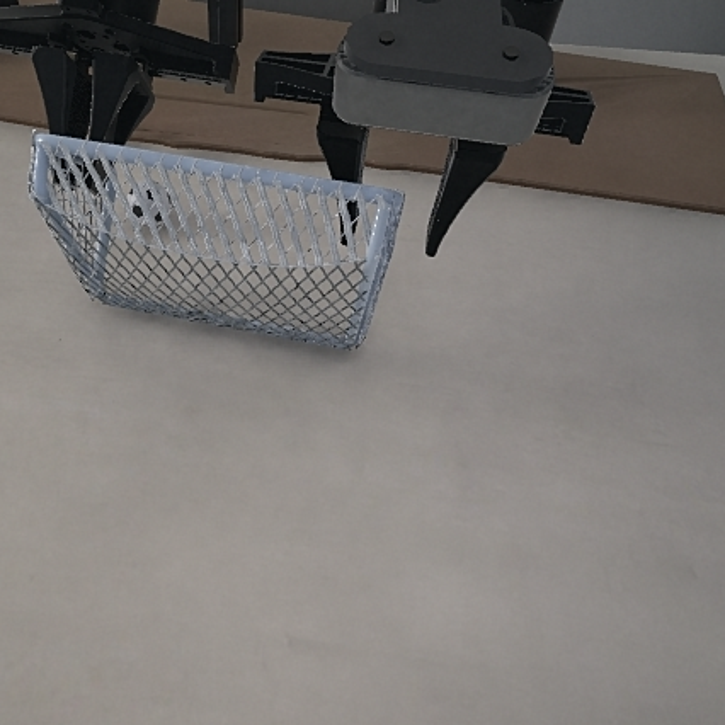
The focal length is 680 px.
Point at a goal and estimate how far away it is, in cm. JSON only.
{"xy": [380, 230], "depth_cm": 33.1}
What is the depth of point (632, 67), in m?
0.737
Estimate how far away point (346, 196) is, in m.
0.330
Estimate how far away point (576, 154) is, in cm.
62.2
